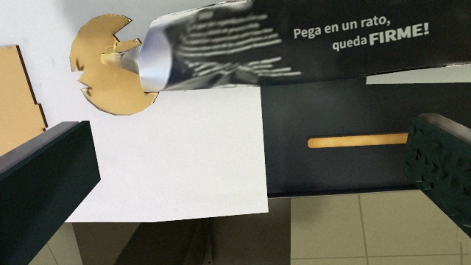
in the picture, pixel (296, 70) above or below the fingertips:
Above.
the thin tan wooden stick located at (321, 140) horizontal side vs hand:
Right.
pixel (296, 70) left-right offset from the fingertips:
Right: 2.7 cm.
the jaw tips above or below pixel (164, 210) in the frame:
Above.
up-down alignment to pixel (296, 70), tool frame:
Up: 1.2 cm.
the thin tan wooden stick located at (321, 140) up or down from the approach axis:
Down.
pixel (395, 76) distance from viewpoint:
16.2 cm.
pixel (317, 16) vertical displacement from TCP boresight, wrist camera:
Up: 3.8 cm.
